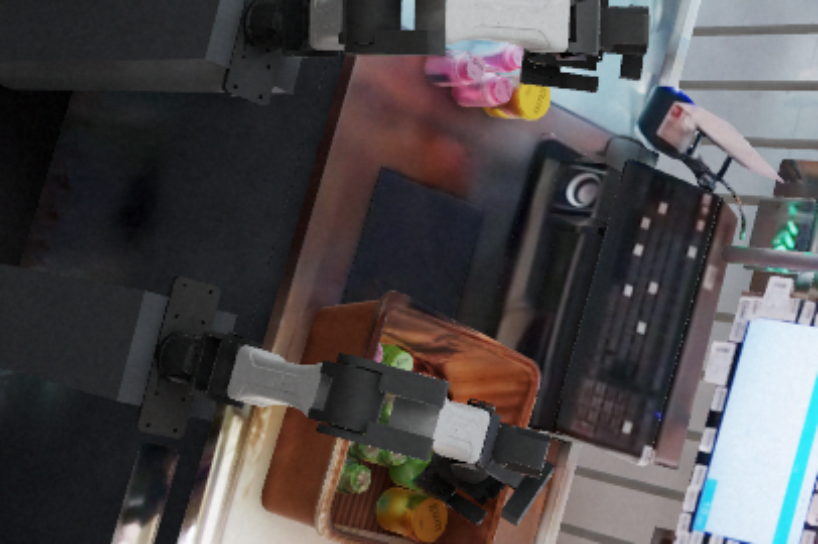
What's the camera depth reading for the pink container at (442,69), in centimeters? 223
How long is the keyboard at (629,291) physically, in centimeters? 40
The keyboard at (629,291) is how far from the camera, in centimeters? 224
